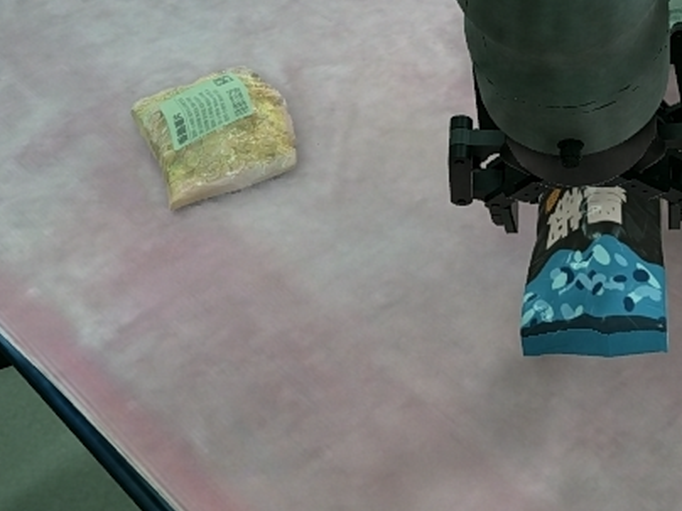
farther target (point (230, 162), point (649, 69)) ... Point (230, 162).
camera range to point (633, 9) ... 49.9 cm.
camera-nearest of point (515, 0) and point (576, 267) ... Point (515, 0).
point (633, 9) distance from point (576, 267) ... 31.1 cm.
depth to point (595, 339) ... 77.1 cm.
